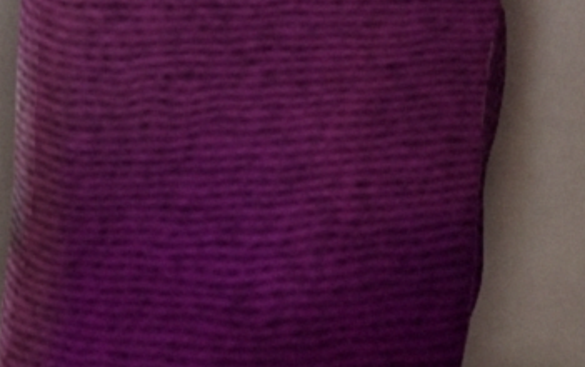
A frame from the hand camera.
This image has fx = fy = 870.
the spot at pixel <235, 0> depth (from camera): 12 centimeters.
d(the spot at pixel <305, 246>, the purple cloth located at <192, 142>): 2 centimeters.
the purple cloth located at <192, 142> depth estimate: 12 centimeters.
